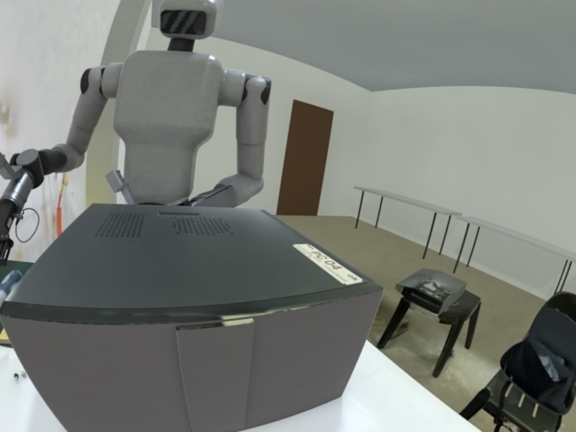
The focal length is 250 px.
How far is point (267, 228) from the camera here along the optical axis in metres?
0.390

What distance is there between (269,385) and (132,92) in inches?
24.04

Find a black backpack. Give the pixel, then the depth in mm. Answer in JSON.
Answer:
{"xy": [525, 361], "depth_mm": 528}

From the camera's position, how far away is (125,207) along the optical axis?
1.225 feet

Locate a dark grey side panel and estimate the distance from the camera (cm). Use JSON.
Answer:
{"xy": [192, 246], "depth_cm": 27.4}

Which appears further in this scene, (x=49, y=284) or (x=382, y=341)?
(x=382, y=341)

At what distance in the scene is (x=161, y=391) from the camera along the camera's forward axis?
0.496ft

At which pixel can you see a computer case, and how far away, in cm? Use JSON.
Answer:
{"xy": [194, 363], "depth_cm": 15.3}

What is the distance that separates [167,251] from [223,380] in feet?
0.471

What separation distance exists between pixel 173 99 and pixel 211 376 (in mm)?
539

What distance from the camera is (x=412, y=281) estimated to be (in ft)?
4.440

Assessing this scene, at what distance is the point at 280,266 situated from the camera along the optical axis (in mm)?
262

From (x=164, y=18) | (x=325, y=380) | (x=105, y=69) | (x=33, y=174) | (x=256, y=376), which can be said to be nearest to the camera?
(x=256, y=376)

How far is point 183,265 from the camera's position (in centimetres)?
22.5

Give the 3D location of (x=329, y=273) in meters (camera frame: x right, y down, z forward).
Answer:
(0.043, 0.061, 0.261)

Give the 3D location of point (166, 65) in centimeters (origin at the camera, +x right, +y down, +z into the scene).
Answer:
(-27.5, -34.0, 46.0)

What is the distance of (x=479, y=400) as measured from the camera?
1.740 ft

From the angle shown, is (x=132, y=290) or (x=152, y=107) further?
(x=152, y=107)

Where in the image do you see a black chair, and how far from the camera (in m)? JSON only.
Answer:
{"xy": [465, 309], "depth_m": 1.152}

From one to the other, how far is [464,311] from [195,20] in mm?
1727

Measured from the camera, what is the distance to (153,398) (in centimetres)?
15.0
